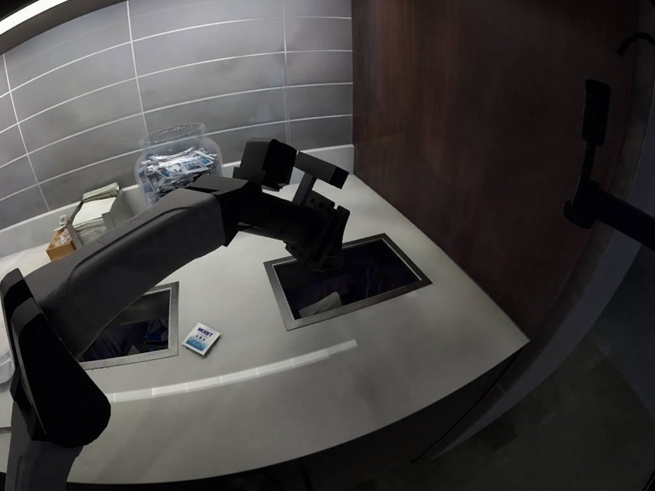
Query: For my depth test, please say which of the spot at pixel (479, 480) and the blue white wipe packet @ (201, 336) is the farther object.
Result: spot at pixel (479, 480)
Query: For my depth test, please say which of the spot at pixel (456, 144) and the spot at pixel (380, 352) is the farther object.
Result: spot at pixel (456, 144)
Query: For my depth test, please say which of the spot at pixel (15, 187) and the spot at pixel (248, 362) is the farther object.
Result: spot at pixel (15, 187)
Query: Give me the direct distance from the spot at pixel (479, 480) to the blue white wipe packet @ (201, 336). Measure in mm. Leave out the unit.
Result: 1218
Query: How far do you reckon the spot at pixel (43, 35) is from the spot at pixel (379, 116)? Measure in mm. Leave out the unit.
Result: 962
